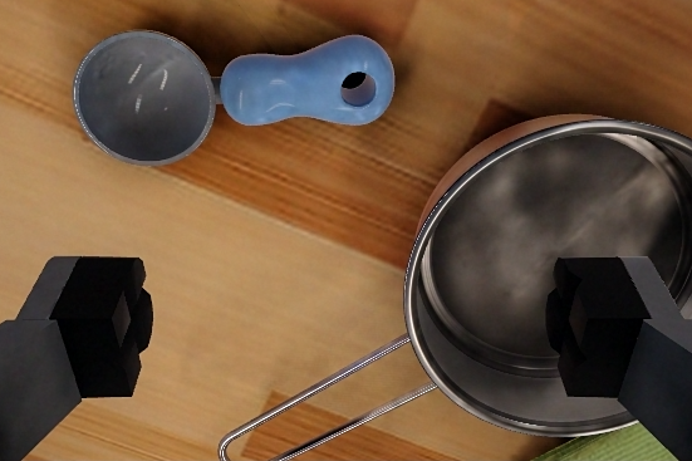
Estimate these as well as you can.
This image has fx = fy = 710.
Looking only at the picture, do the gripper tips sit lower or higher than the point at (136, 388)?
The gripper tips are higher in the picture.

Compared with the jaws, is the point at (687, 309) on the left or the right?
The answer is right.

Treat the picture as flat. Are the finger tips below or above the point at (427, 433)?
In the picture, the finger tips are above the point at (427, 433).

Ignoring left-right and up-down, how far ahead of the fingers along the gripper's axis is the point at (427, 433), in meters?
0.061m.

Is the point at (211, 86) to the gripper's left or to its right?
I'm going with left.

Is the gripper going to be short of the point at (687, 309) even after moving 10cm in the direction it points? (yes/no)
No.

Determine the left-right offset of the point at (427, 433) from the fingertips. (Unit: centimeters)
It comes to 2.8cm right.

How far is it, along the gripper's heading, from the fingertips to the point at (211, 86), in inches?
About 2.9in, forward only.

